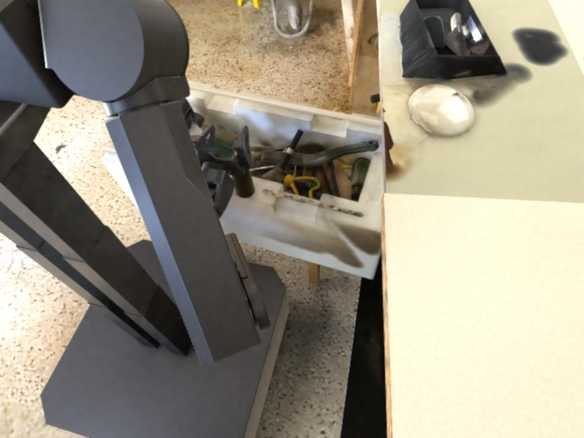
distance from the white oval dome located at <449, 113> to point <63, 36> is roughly 61 cm
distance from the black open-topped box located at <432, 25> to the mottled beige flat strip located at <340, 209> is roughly 45 cm
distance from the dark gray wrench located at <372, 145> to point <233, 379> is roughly 76 cm
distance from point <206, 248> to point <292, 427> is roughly 103 cm
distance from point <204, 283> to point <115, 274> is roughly 35 cm
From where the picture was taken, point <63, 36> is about 41 cm away.
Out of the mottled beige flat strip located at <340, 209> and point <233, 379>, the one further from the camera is point <233, 379>.
